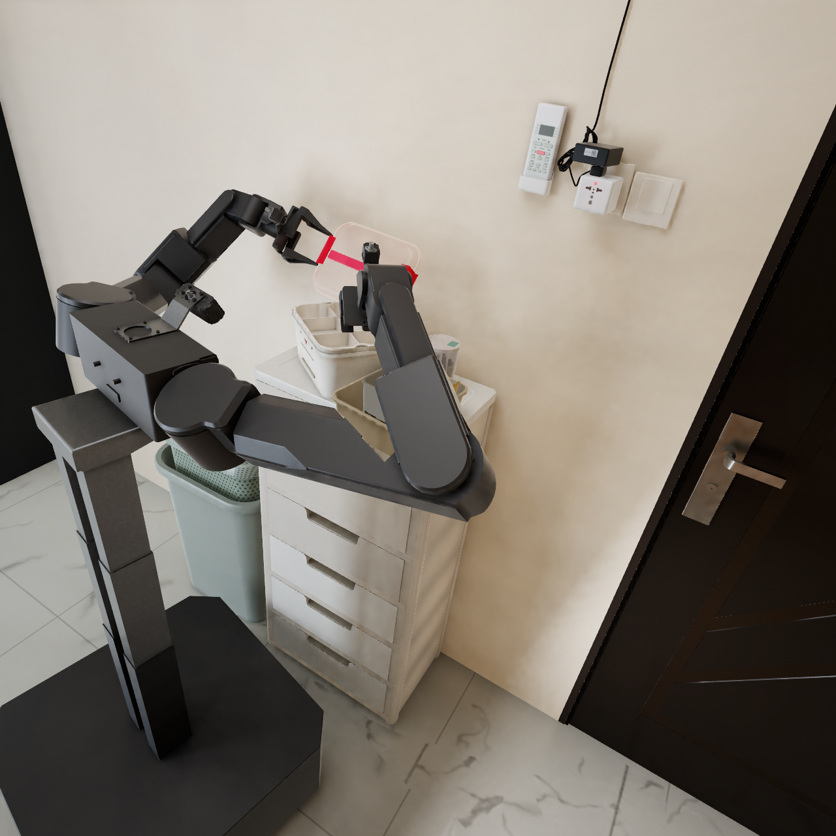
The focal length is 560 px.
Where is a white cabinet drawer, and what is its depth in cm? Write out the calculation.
Position in the image: (341, 630)
Endpoints: (272, 590), (389, 664)
Span in pixels = √((389 − 272)² + (664 − 590)²) = 138 px
Real span ≈ 41.4 cm
Distance from the camera = focal length × real span ÷ span in pixels = 560 × 41.4 ÷ 138 = 168.0 cm
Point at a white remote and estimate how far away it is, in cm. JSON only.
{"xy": [552, 120], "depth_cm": 100.0}
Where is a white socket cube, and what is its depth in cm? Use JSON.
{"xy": [603, 192], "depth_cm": 94.9}
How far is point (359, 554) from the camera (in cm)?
136.3
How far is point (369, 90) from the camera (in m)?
1.172
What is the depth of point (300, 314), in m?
1.295
